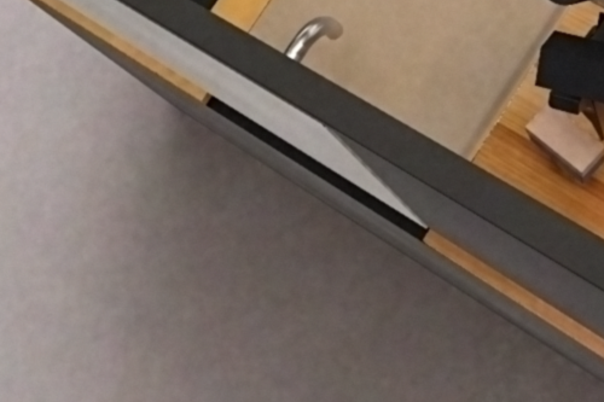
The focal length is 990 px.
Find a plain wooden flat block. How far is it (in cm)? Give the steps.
Position in the image: (550, 124)
Edges: (535, 114), (595, 163)
Size in pixels = sqrt((595 - 535)^2 + (163 - 114)^2) = 77 px
Actual size ≈ 6.1 cm
Depth = focal length * actual size / size in pixels = 990 * 6.1 / 77 = 78.4 cm
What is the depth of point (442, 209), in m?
0.631
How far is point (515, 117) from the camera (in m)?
0.862
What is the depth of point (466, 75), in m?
0.887
